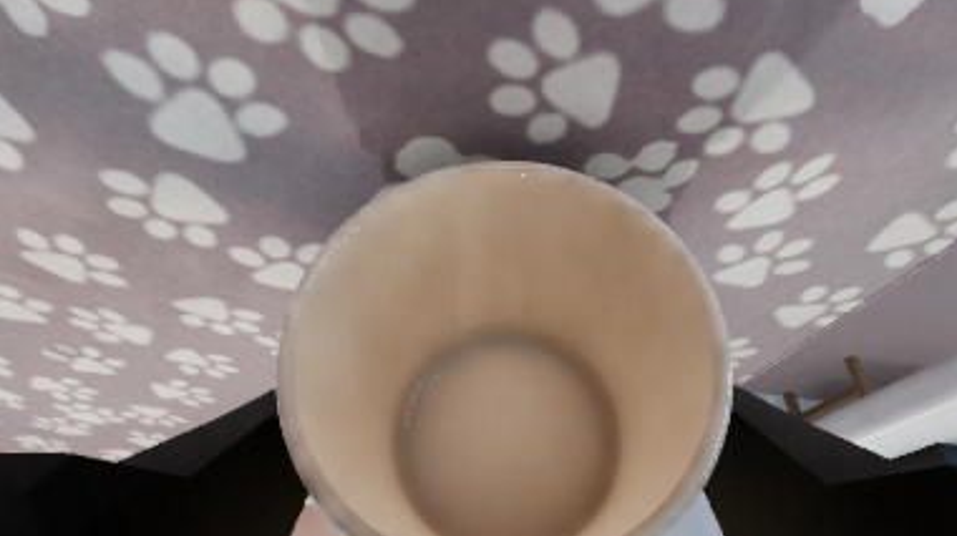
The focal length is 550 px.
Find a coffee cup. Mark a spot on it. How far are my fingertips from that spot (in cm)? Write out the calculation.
Where the fingertips would meet: at (504, 379), depth ≈ 13.5 cm
Coffee cup: at (482, 323), depth ≈ 17.1 cm
Forward = object depth − fingertip depth = 17.1 − 13.5 = 3.6 cm
Right of the fingertips ≈ -0.5 cm
Down from the fingertips ≈ -0.7 cm
Total distance = √(forward² + right² + down²) = √(3.6² + (-0.5)² + (-0.7)²) = 3.7 cm
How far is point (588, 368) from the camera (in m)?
0.165
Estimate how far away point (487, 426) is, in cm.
16.1
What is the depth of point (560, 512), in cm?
14.7
